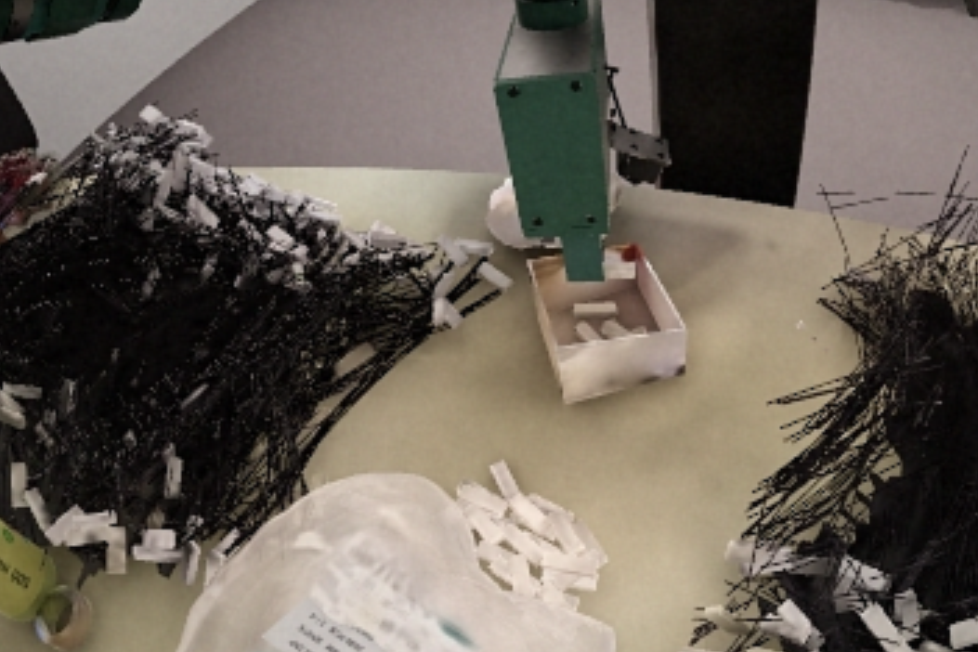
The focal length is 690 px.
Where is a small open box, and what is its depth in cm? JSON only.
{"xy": [667, 344], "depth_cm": 45.3}
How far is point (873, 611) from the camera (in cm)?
32.0
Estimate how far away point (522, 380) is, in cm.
50.0
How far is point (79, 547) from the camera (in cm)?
42.6
